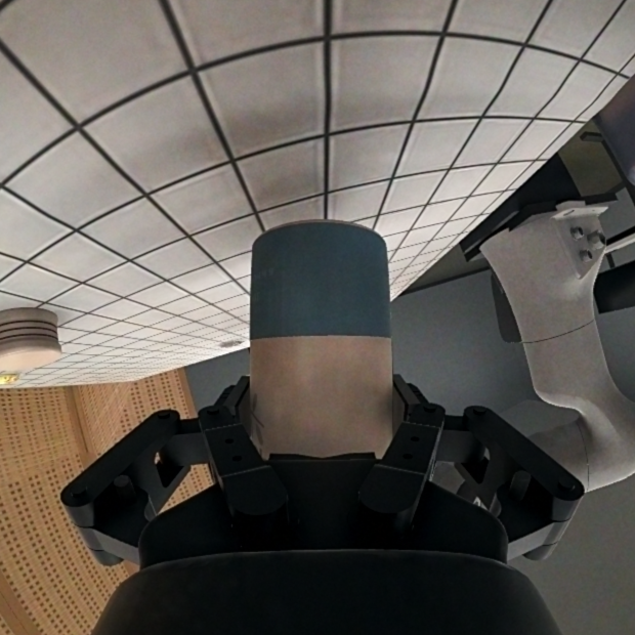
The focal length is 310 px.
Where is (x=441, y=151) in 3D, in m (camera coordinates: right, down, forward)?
(0.064, -0.087, 0.138)

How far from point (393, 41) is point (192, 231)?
0.129 m

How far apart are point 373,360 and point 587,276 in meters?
0.353

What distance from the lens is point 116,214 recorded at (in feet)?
0.363

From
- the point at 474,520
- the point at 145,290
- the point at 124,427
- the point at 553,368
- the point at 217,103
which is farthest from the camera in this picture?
the point at 124,427

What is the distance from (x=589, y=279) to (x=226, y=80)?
41.9 cm

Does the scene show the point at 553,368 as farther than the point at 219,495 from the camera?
Yes

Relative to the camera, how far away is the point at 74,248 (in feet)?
0.386

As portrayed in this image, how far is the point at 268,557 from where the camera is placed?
0.025 meters

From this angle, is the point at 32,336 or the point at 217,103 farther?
the point at 32,336

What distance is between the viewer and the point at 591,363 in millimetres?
270

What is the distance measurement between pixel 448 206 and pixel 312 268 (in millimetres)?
161

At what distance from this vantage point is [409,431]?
0.275 feet

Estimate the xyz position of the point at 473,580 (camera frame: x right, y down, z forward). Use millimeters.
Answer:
(16, 27, 21)

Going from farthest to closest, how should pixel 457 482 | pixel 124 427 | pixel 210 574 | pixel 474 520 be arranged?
1. pixel 124 427
2. pixel 457 482
3. pixel 474 520
4. pixel 210 574

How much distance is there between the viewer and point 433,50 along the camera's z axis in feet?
0.235

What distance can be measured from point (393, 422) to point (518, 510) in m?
0.074

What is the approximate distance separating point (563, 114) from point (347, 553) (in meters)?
0.206

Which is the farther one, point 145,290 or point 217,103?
point 145,290

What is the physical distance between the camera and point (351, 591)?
0.066 ft

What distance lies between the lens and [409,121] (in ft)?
0.361

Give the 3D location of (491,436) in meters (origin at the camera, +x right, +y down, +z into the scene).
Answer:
(0.055, 0.038, 0.084)

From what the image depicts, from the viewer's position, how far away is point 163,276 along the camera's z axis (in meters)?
0.191
